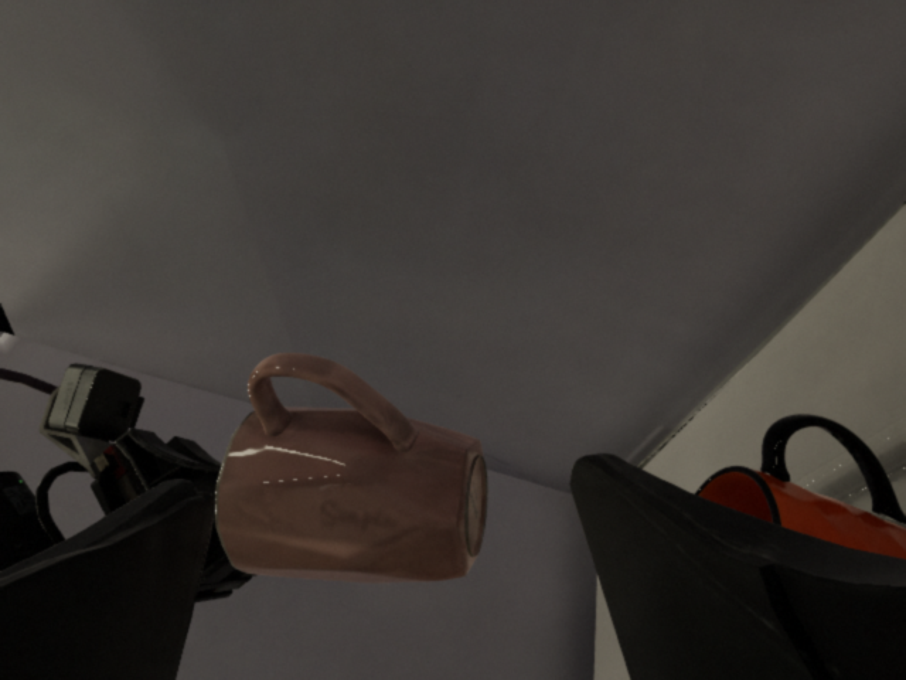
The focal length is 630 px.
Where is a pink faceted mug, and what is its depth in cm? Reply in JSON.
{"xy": [347, 472], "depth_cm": 27.3}
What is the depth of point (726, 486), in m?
0.32
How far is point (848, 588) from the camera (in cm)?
6.8
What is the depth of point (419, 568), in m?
0.28
